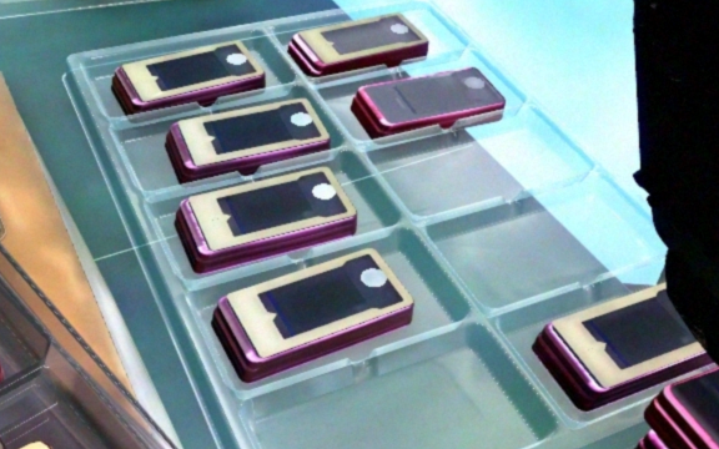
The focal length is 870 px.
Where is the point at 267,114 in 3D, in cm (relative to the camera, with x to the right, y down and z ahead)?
(-6.5, -7.8, 61.9)

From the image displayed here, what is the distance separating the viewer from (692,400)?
401 millimetres

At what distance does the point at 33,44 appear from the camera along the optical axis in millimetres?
705

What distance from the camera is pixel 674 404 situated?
0.398 m

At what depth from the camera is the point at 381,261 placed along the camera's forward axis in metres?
0.517

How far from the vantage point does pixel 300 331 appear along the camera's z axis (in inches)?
18.70

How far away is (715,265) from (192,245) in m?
0.315

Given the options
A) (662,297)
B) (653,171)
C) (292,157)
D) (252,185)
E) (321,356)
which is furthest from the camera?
(292,157)

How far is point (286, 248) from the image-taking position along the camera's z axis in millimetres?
537

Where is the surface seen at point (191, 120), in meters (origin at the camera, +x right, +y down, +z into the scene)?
(-0.116, -0.072, 0.607)

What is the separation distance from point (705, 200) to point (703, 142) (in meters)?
0.024

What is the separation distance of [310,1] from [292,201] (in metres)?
0.300

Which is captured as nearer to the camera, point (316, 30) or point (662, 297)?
point (662, 297)

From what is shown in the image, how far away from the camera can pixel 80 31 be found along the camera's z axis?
724 mm

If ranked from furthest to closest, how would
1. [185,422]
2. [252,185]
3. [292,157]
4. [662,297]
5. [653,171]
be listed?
[292,157] > [252,185] > [662,297] > [185,422] > [653,171]

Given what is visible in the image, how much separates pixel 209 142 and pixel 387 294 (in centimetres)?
17.6

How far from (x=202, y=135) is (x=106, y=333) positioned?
173 mm

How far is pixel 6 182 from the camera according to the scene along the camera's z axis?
562mm

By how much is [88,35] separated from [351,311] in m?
0.378

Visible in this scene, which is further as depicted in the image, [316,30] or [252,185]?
[316,30]

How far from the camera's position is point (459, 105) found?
2.115ft

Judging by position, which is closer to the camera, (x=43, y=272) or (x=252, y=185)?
(x=43, y=272)

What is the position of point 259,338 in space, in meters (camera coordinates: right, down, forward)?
(-0.054, 0.061, 0.468)
